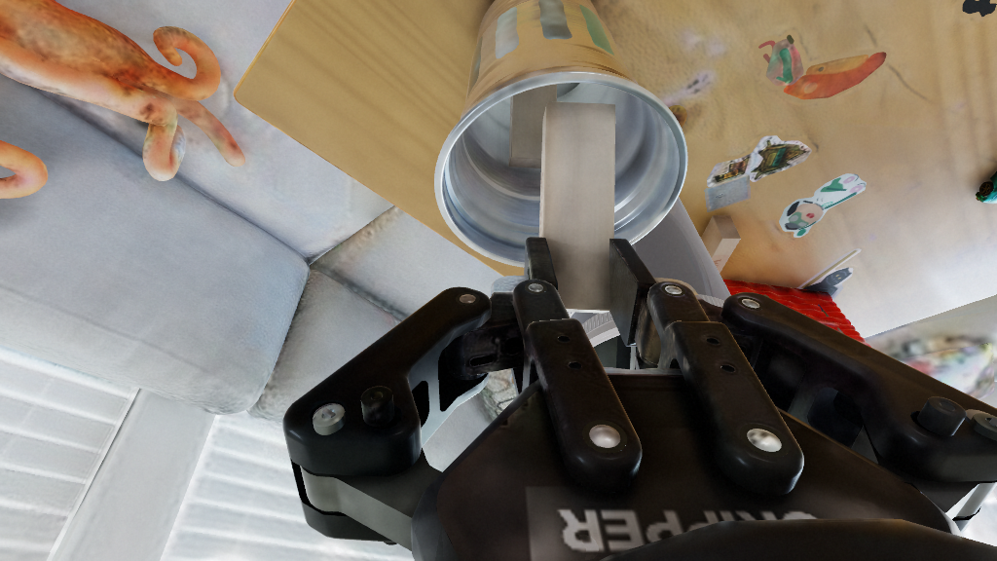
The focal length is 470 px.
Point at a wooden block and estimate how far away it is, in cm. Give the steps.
Location: (575, 215)
Edges: (575, 311), (578, 102)
Size in the image = √((578 − 575)² + (311 − 102)²) = 209 px
Physical size ≈ 7.6 cm
Depth = focal length × physical size / size in the image = 470 × 7.6 / 209 = 17.1 cm
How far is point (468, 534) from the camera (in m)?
0.065
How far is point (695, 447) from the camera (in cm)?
8.1
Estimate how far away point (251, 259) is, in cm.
106.3
